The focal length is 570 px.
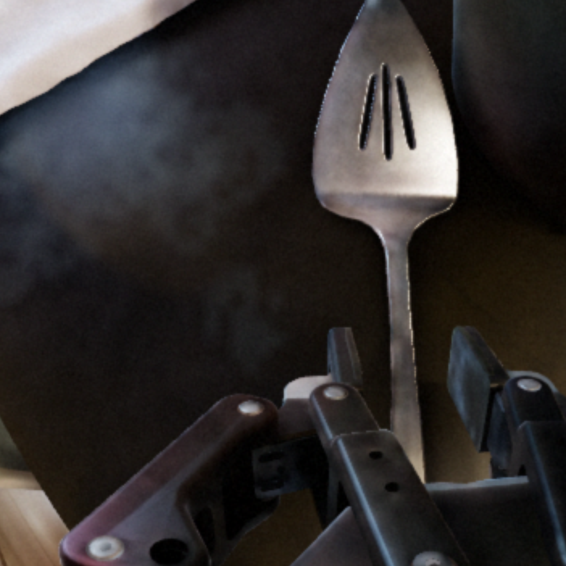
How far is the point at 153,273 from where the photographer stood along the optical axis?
0.731 feet

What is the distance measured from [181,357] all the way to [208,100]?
0.121 meters

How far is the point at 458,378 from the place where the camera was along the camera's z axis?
159 millimetres

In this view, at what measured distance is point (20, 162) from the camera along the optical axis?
246mm

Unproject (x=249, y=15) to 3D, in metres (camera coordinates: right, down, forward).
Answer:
(-0.018, -0.141, 0.275)

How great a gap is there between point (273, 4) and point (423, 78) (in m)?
0.104

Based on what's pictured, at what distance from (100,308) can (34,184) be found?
7.3 cm

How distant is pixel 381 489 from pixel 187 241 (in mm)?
161

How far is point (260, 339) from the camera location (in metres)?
0.212

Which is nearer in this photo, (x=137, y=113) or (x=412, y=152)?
(x=412, y=152)

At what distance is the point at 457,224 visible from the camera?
0.227 meters

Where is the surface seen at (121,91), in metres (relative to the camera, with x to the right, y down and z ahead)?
(-0.080, -0.093, 0.258)

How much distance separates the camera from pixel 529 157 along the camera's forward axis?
201mm

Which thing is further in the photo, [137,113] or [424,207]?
[137,113]

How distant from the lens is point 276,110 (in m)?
0.250

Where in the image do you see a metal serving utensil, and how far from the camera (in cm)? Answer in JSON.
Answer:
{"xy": [378, 183], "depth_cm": 23.0}

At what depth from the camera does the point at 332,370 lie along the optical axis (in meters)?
0.141
